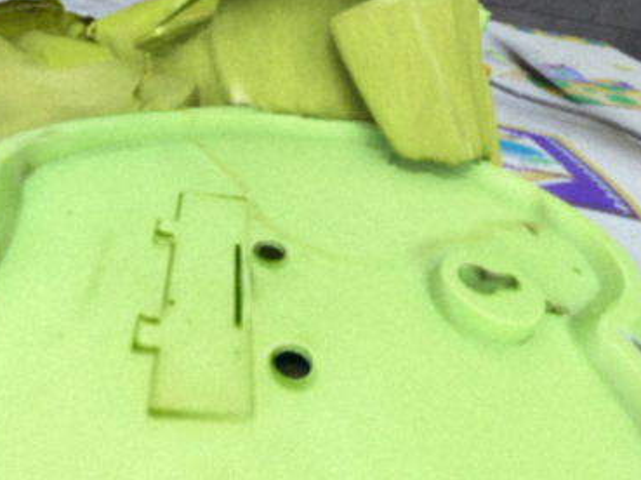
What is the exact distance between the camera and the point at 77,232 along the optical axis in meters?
0.10

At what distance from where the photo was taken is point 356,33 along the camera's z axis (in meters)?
0.15

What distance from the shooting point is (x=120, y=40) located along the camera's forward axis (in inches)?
6.87

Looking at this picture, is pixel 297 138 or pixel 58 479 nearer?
pixel 58 479

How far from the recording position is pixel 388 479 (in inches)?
2.83

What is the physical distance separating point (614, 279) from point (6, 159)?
160 millimetres

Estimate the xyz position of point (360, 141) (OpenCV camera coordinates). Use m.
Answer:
(0.013, -0.034, 0.162)

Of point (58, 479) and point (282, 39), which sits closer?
point (58, 479)

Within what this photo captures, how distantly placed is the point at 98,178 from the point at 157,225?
2.4 centimetres

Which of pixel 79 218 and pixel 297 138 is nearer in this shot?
pixel 79 218

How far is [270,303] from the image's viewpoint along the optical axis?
0.09 m

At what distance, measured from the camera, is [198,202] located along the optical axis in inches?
4.49

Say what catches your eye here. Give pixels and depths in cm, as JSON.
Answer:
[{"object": "green rag", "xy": [240, 39], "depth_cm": 15.0}]

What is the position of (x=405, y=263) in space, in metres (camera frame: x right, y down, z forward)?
(0.021, 0.006, 0.117)

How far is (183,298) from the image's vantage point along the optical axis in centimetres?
8.9

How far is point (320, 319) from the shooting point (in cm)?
9.5

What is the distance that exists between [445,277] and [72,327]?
0.08 meters

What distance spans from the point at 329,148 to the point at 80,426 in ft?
0.38
